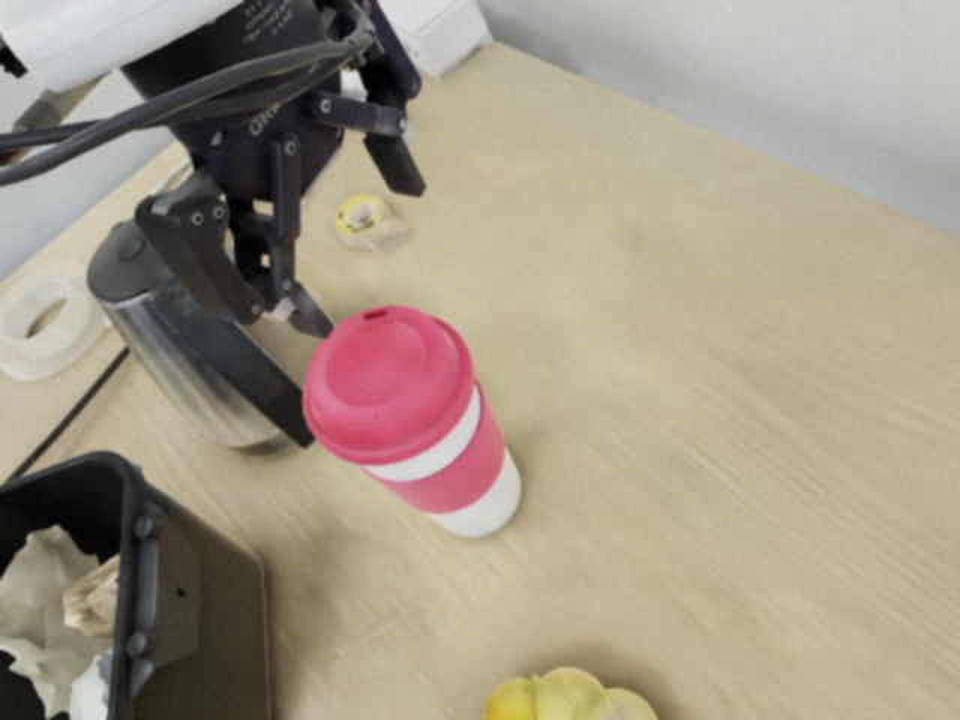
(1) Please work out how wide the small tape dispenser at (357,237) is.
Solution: About 52mm
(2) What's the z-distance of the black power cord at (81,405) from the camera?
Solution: About 695mm
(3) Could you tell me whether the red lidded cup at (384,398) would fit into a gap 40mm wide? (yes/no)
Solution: No
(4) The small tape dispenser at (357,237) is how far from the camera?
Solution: About 701mm
